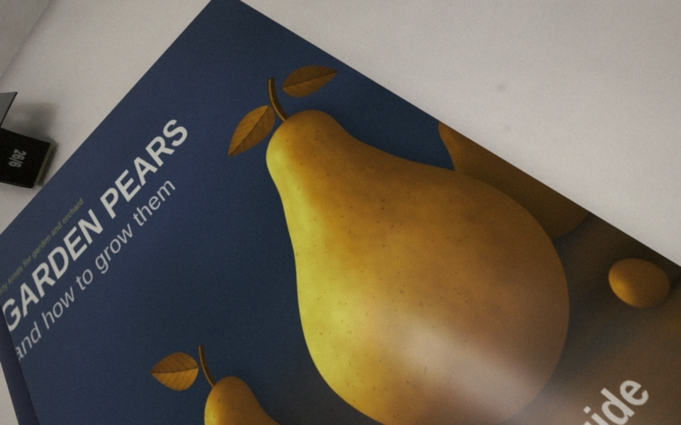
Depth of pixel <166, 403> from the viewer?
7.5 centimeters

What's the distance to pixel <386, 355> from the camera position?
6.3 centimeters

Which of pixel <523, 26> or pixel <377, 221> is the shorter distance from the camera?
pixel <377, 221>

need distance pixel <386, 355> to pixel <655, 225>
11.8 centimeters

Work out how far pixel <334, 174> is from the camera's viewpoint.
7.8 centimeters

Pixel <227, 410> is less than 3 centimeters from camera, true?
no

Find the distance between pixel <655, 225> and the camera.
8.8 centimeters

